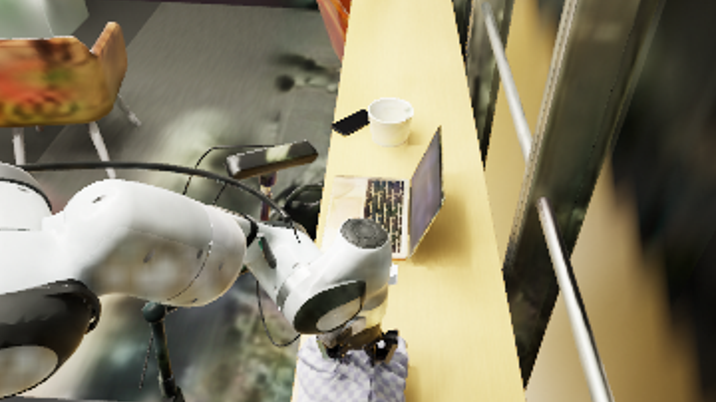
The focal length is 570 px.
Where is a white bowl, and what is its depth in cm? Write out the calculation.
Position in the image: (386, 126)
Opposite edges: (369, 122), (411, 122)
Size in the image = 411 − 369 = 42 px
Real size ≈ 12.4 cm
Distance from the camera = focal length × real size ÷ size in the image = 570 × 12.4 ÷ 42 = 168.3 cm
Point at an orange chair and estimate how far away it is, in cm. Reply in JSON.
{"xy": [34, 94], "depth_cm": 227.4}
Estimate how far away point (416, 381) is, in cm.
115.2
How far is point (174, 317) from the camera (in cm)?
210.5
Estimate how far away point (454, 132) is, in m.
1.837
